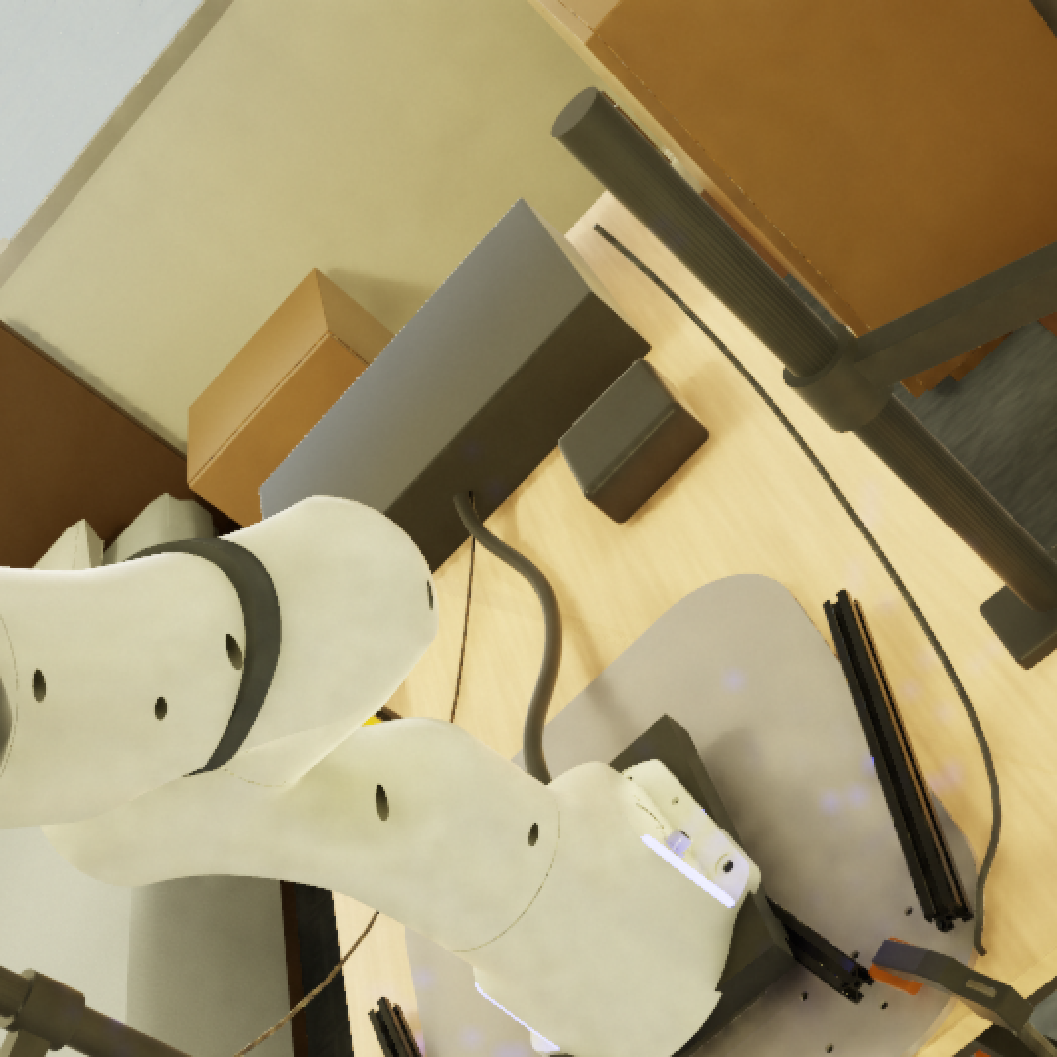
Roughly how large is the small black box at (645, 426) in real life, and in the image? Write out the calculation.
Real size ≈ 12.1 cm
Opposite edges: (582, 490), (679, 393)
Apparent size = √((679 − 582)² + (490 − 393)²) = 137 px
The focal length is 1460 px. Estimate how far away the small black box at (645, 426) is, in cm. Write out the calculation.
Distance = focal length × real size / apparent size = 1460 × 12.1 / 137 = 128.9 cm
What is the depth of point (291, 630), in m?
0.666
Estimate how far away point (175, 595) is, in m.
0.652
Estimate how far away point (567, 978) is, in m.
0.829
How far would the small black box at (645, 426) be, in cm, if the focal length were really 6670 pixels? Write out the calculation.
Distance = focal length × real size / apparent size = 6670 × 12.1 / 137 = 589.1 cm
